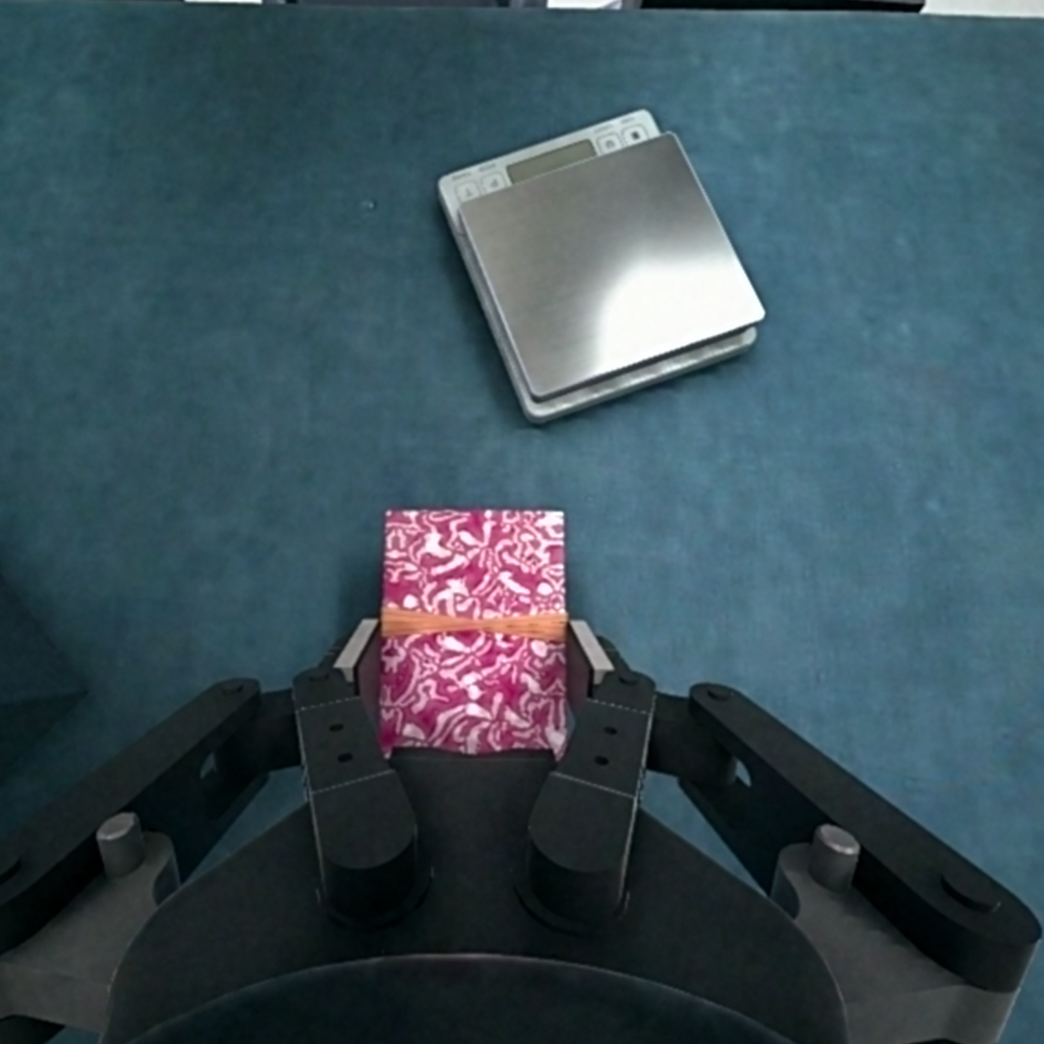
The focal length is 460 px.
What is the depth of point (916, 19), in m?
0.23
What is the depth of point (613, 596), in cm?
19.4
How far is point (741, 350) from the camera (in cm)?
20.1
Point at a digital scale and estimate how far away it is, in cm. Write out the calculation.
Location: (538, 225)
Opposite edges: (483, 308), (716, 215)
Size in the image = sqrt((716 - 483)^2 + (308 - 215)^2) = 251 px
Physical size: about 10.5 cm
Depth = focal length * physical size / size in the image = 460 * 10.5 / 251 = 19.2 cm
